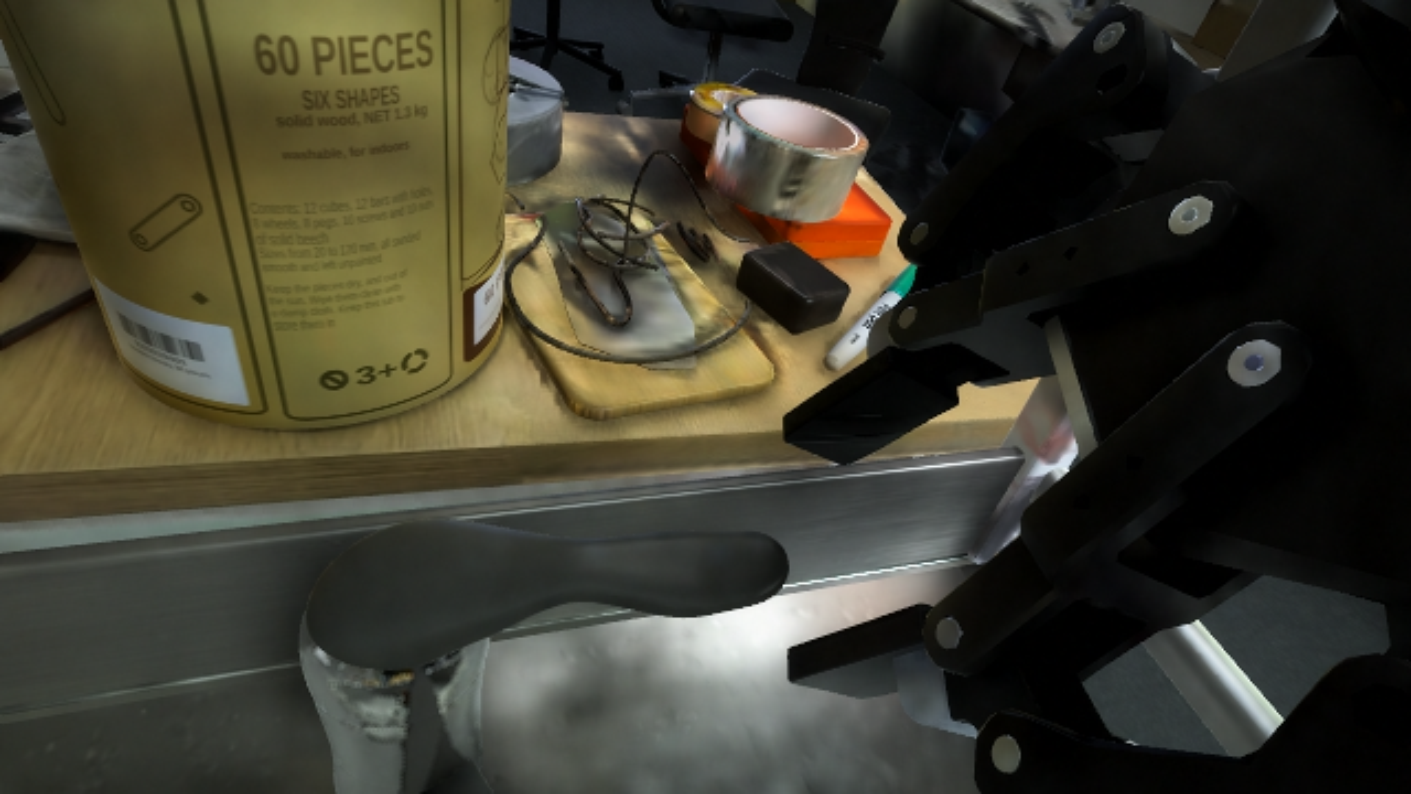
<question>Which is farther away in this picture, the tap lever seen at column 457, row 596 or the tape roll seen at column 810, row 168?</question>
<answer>tape roll</answer>
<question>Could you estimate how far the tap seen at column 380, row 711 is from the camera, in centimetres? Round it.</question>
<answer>18</answer>
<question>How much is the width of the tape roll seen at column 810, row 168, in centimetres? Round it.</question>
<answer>10</answer>
